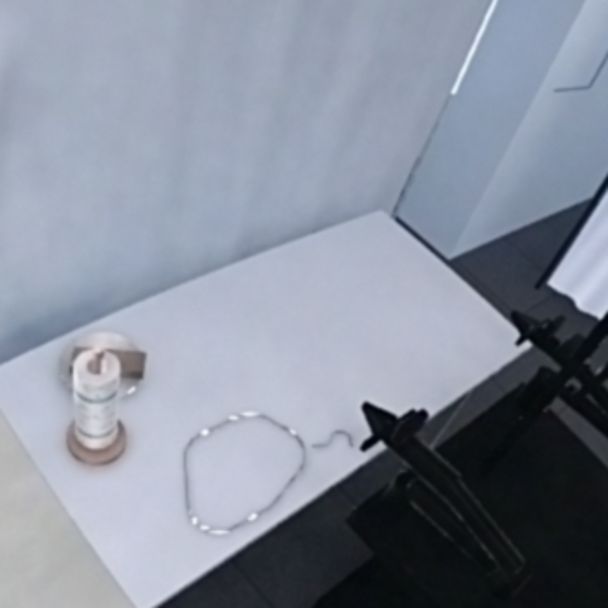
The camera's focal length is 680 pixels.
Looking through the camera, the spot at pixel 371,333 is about 1.8 m away.
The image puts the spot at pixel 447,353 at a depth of 1.9 m.
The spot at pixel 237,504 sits 1.4 m from the camera.
